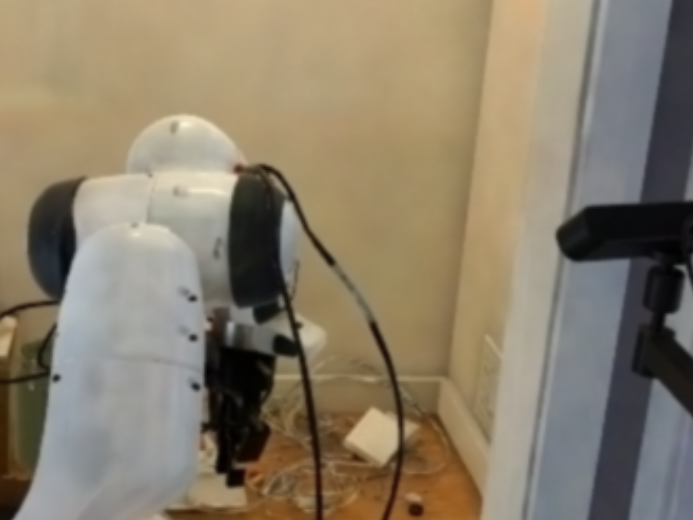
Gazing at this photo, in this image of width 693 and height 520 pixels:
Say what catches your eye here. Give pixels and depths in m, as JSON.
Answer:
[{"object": "white rectangular adapter", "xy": [382, 447], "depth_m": 2.005}]

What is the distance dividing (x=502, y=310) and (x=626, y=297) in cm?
55.9

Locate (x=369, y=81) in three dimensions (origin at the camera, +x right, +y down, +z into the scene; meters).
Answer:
(0.033, -0.261, 2.016)

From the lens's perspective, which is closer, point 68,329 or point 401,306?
point 68,329

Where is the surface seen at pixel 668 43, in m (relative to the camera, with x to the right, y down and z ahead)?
(0.297, -0.201, 1.298)

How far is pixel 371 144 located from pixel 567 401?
749 mm

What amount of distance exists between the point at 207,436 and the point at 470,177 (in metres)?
0.55

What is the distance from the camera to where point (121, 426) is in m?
0.92

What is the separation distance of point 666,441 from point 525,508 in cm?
16.6

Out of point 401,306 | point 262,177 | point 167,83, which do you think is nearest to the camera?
point 262,177

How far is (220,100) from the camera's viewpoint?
1988 mm

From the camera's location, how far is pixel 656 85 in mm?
1295

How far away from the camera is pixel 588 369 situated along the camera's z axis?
4.548ft

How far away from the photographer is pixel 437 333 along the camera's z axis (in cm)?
217.4

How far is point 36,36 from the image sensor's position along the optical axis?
1912 mm

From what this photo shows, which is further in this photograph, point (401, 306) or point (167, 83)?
point (401, 306)

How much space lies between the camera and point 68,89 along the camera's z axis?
194.5 cm

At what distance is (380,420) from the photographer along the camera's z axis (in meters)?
2.03
